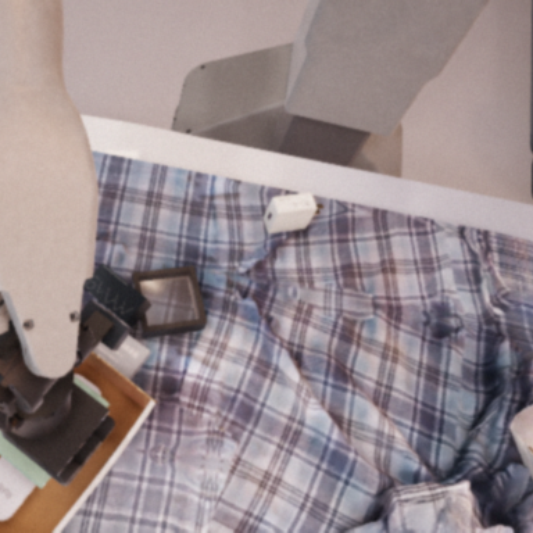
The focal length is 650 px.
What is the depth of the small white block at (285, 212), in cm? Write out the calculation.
Actual span ~ 7.0 cm
Edge pixels: (264, 216), (323, 207)
Span in pixels = sqrt((323 - 264)**2 + (216 - 207)**2) = 60 px
Distance = focal length * actual span / span in pixels = 650 * 7.0 / 60 = 75.8 cm
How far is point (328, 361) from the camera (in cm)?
70.4
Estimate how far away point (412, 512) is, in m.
0.61
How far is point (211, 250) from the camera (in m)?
0.76
